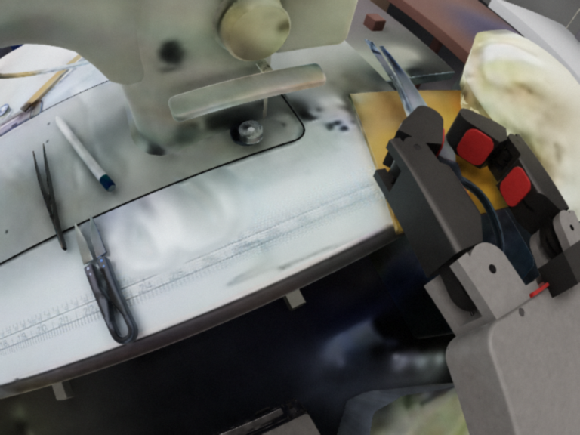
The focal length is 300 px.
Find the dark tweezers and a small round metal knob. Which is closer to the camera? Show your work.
Dark tweezers: at (55, 219), depth ≈ 19.4 cm
Small round metal knob: at (250, 133), depth ≈ 24.3 cm
Compare the depths: 19.4 < 24.3
Closer: dark tweezers
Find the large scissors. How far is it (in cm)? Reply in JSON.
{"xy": [406, 95], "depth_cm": 26.4}
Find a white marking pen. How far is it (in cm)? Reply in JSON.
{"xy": [79, 150], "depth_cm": 22.2}
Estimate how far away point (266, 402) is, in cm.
78.7
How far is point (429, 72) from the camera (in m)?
0.43
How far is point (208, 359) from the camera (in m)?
0.82
